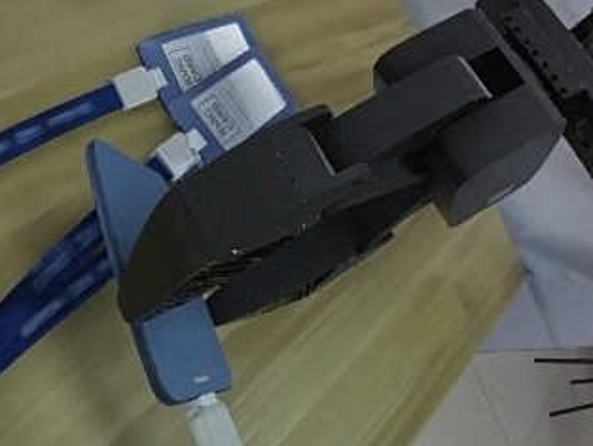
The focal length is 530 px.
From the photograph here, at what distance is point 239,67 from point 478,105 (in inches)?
11.85

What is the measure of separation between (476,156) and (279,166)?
0.062 m

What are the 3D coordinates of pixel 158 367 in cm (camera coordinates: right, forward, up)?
(-5.0, 18.1, -4.9)

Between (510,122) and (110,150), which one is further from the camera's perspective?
(110,150)

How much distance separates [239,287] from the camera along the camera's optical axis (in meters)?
0.250

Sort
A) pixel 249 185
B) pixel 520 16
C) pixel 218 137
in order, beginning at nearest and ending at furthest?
pixel 249 185
pixel 520 16
pixel 218 137

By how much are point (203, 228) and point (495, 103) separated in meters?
0.099

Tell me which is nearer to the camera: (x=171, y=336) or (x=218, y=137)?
(x=171, y=336)

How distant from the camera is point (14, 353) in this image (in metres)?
0.289

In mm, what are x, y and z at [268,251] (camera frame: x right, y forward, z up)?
(-9, 171, -9)

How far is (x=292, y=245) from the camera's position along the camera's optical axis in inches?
9.81

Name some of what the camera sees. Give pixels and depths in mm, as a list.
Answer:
- blue lanyard [8, 139]: 312 mm
- blue badge holder [173, 355]: 195 mm

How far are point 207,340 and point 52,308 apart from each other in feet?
0.453

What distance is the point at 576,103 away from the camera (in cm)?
18.5

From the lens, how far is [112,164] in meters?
0.215

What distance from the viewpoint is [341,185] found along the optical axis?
151mm

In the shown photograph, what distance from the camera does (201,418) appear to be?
0.633ft

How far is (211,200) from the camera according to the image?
0.504 ft
